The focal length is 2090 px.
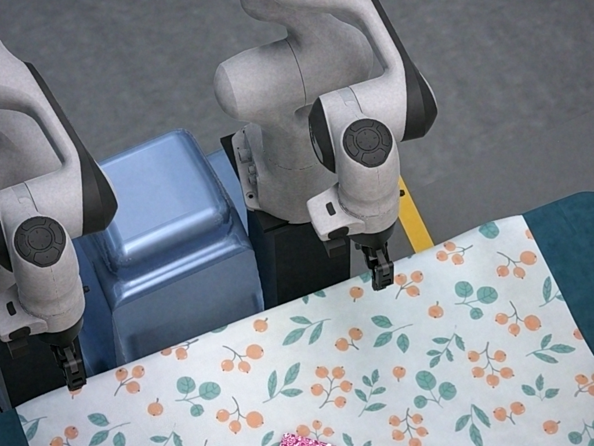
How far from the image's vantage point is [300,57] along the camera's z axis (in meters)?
3.222

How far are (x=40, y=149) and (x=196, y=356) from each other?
1.527 feet

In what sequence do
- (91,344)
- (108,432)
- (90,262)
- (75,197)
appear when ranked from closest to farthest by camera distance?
(75,197)
(108,432)
(90,262)
(91,344)

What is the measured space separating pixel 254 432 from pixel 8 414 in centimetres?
39.6

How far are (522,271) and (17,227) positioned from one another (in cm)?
102.2

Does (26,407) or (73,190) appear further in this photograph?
(26,407)

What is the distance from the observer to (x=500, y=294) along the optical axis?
135.53 inches

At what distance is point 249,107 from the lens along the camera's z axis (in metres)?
3.222

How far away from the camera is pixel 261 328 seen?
3.416 meters

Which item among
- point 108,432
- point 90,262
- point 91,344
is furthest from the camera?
point 91,344

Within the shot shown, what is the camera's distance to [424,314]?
342.4cm

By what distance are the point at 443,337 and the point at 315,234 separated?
0.311 meters

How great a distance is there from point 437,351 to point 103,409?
1.796 feet

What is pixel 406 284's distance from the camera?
3.455 m

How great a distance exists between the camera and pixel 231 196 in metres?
4.077

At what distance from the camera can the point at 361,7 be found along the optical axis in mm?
2959

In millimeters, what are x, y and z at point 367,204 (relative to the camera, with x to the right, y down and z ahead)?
(99, -26, 2925)

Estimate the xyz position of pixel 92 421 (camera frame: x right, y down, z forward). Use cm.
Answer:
(-32.6, 31.6, 333.0)

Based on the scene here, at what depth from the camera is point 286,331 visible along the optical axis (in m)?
3.412

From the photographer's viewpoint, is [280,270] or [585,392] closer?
[585,392]

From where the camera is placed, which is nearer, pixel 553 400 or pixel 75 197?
pixel 75 197

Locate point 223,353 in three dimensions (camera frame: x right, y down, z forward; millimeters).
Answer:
(-120, 212, 3391)

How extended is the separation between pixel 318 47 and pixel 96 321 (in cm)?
83.9
